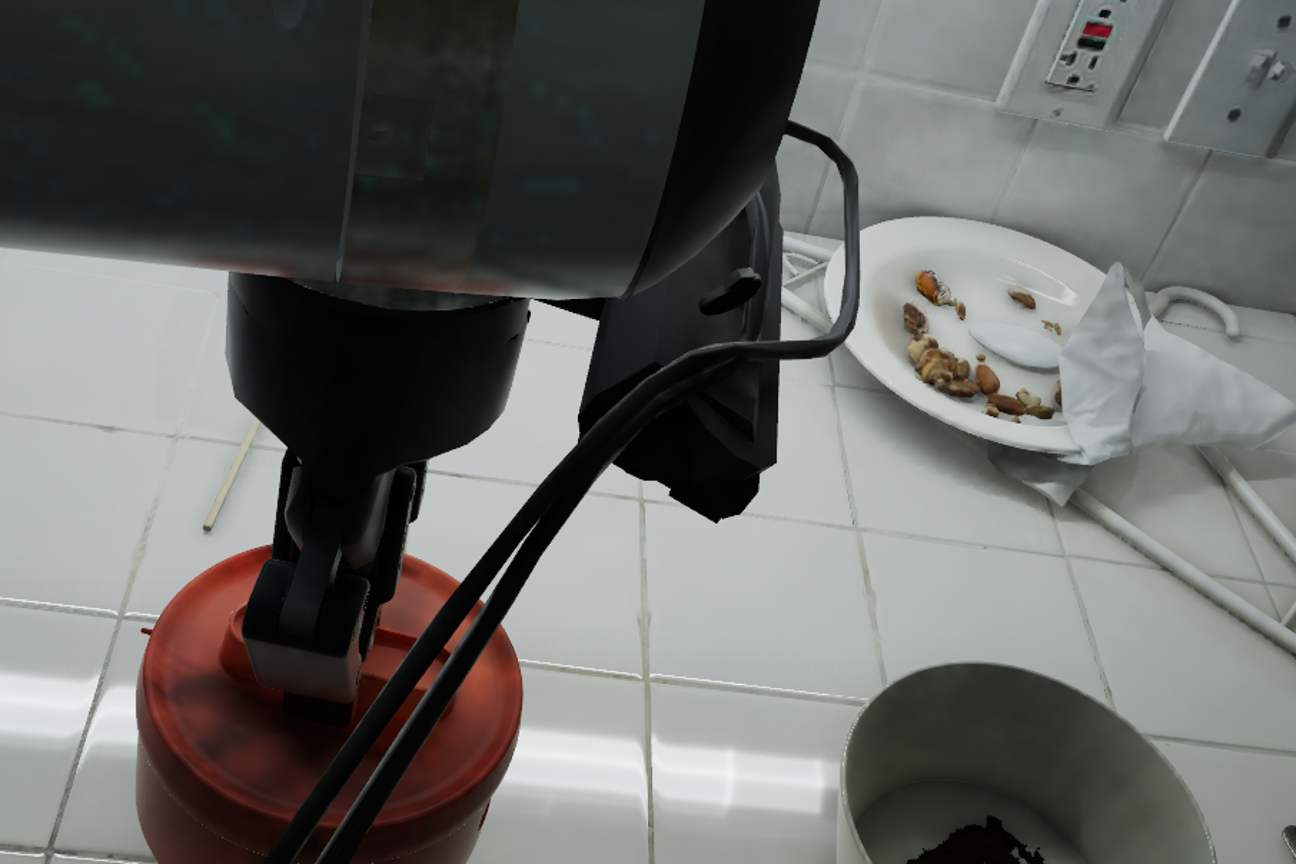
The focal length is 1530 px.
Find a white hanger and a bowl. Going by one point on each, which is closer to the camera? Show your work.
White hanger: at (1183, 570), depth: about 77.8 cm
Bowl: at (1059, 747), depth: about 62.6 cm
Compare the depths: 62.6 < 77.8
Closer: bowl
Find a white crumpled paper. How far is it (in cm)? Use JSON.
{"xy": [1107, 406], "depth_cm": 79.9}
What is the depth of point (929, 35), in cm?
85.8
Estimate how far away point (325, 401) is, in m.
0.365
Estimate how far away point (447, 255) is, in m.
0.226
